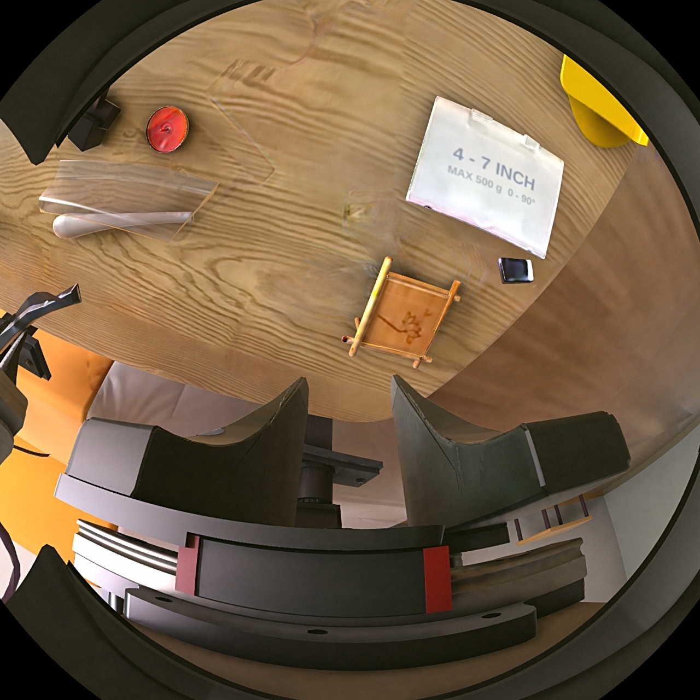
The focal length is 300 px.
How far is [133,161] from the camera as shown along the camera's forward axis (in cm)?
15.1

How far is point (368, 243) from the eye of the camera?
21.5 centimetres

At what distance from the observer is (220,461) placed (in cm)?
5.5

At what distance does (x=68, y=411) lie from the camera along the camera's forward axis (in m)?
0.43

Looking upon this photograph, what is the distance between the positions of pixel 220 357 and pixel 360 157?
0.24 m

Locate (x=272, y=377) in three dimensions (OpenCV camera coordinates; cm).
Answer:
(-8.5, 3.0, 31.7)

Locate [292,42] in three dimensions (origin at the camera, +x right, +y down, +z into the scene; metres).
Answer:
(-0.036, -0.192, 0.110)

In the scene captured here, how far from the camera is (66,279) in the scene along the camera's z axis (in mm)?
212

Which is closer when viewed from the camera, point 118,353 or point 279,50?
point 279,50

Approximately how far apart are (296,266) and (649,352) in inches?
66.02

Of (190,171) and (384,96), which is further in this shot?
(190,171)

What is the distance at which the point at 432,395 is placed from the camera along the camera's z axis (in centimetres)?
104.1

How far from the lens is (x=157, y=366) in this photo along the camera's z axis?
30.4 cm

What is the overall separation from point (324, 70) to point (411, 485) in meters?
0.23

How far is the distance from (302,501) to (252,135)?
442 mm

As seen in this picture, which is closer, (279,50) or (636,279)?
(279,50)

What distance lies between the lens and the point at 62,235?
0.16 meters
